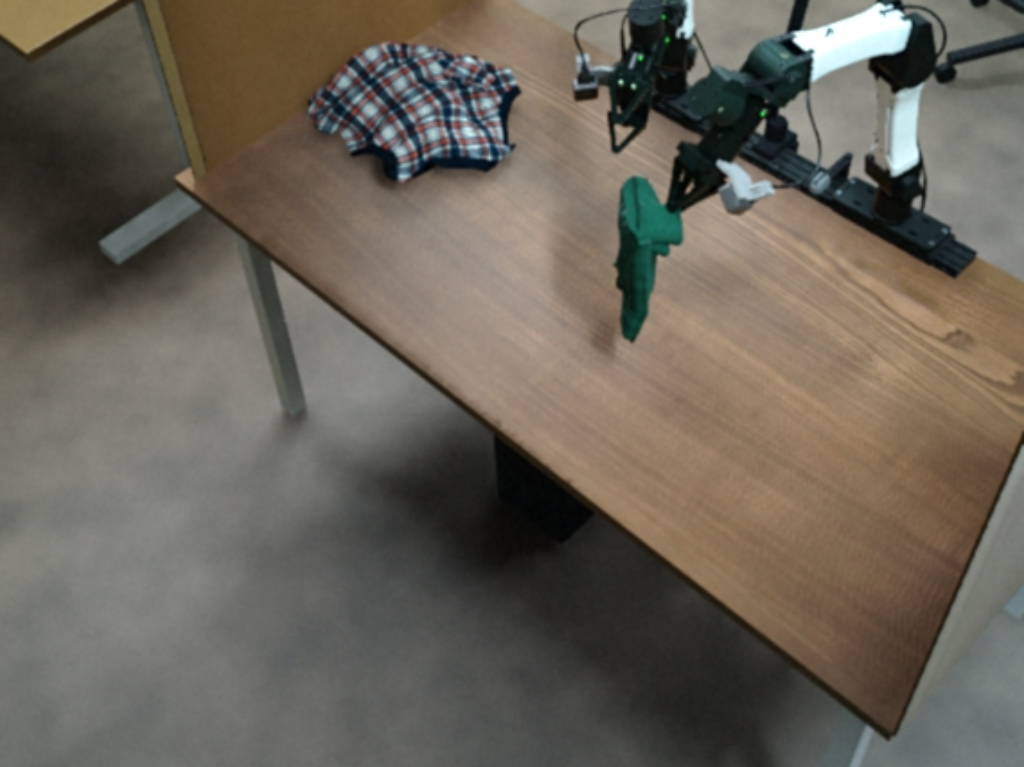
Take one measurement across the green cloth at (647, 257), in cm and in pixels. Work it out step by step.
Physical size ~ 21.0 cm
Opposite edges: (641, 326), (653, 190)
Size in pixels = sqrt((653 - 641)**2 + (326 - 190)**2) = 137 px
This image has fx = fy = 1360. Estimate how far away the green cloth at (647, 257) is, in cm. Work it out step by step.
Distance = focal length * physical size / size in pixels = 1360 * 21.0 / 137 = 208.5 cm
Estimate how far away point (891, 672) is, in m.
1.843
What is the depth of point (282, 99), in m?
2.623
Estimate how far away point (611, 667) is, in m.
2.675
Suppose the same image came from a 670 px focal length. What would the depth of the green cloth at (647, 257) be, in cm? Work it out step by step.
Distance = focal length * physical size / size in pixels = 670 * 21.0 / 137 = 102.7 cm
